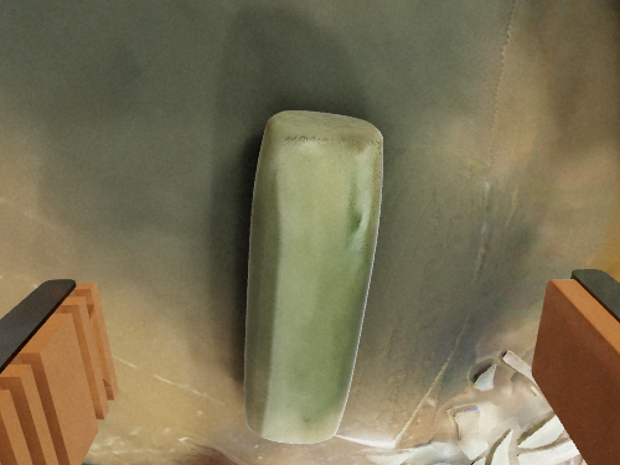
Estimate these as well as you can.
fingertips to the wood chip at pixel x=476, y=444, forward component along the gripper's pointing direction only? [cm] Digits only.

12.5

fingertips to the surface at x=244, y=65, forward component along the gripper's pointing direction only? [cm] Digits only.

9.6

fingertips to the surface at x=442, y=272, forward component along the gripper's pointing direction only? [cm] Digits only.

10.9

fingertips to the surface at x=199, y=339, forward component along the gripper's pointing direction only? [cm] Digits only.

11.5

The surface at x=199, y=339 sideways from the fingers: how far? [cm]

left by 4.2

Need to know: does aligning with the wood chip at pixel x=476, y=444 require a leftward move of the jaws? (Y/N)

N.

Gripper-to-surface at x=244, y=65 alignment offset, please. [cm]

left by 1.9 / up by 2.5

